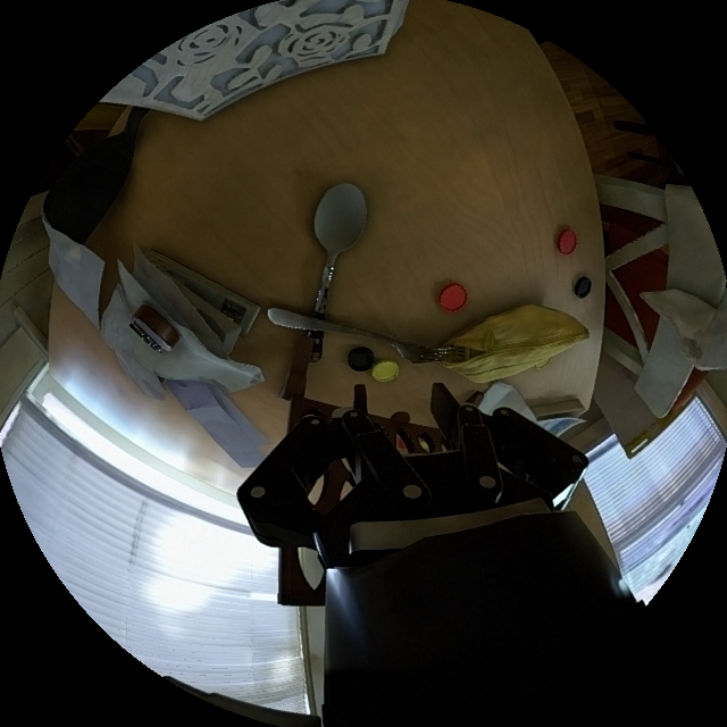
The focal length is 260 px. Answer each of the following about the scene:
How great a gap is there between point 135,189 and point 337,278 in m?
0.232

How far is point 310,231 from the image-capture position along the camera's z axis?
0.198 metres

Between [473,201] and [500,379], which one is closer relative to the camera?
[473,201]

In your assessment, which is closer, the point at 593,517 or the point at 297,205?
the point at 297,205

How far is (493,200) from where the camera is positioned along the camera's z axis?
18.6 centimetres

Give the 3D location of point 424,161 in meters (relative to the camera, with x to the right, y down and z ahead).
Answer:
(0.051, -0.168, 0.164)

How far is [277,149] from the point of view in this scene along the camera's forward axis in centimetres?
14.6

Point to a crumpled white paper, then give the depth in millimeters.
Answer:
(186,361), 225 millimeters

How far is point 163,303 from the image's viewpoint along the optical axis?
0.177 m

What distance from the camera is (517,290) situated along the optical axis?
9.92 inches

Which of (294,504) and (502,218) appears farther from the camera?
(502,218)

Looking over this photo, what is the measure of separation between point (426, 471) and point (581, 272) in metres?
0.341

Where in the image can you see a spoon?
(344, 218)

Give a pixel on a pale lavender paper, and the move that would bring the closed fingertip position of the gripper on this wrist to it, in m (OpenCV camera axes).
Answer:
(207, 407), offset (-0.250, 0.042, 0.152)

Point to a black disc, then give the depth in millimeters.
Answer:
(362, 353), 287 millimeters

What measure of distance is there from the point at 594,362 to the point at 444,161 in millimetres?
463

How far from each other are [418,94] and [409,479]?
0.258m

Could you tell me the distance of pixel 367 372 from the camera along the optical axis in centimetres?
31.2

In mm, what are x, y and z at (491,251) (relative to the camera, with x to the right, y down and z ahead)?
(129, -113, 221)

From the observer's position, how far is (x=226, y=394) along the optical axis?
31.5cm

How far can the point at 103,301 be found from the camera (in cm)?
19.5
